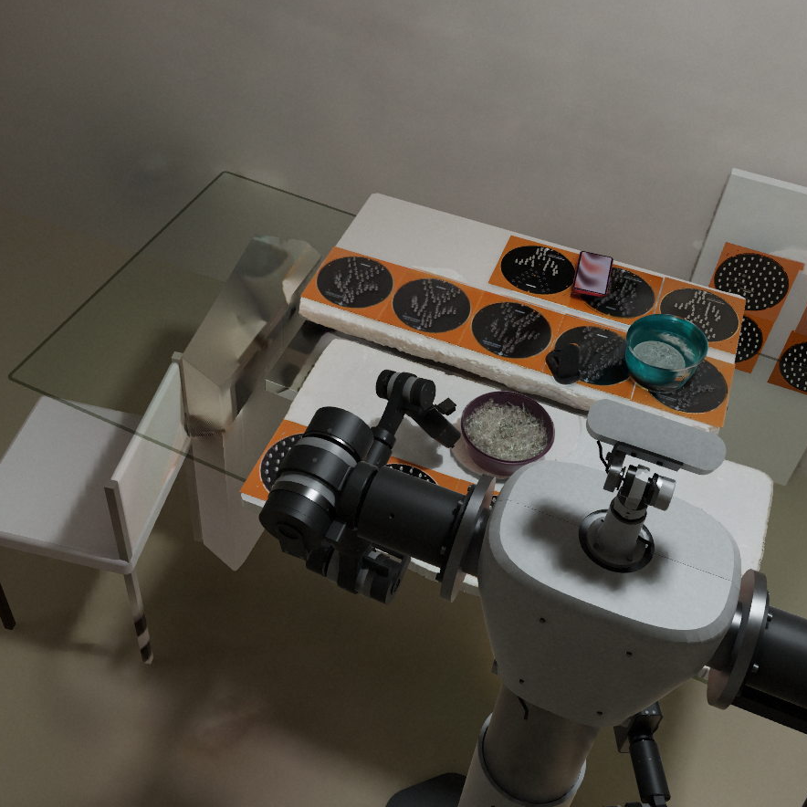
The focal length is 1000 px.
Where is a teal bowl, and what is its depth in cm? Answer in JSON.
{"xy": [643, 330], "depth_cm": 229.8}
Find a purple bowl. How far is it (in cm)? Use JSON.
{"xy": [494, 466], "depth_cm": 204.7}
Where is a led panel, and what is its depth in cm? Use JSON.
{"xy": [543, 277], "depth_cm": 250.0}
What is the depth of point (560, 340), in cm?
234.6
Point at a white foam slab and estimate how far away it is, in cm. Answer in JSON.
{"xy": [392, 225], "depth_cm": 261.9}
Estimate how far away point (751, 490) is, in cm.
208.7
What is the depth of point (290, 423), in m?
2.151
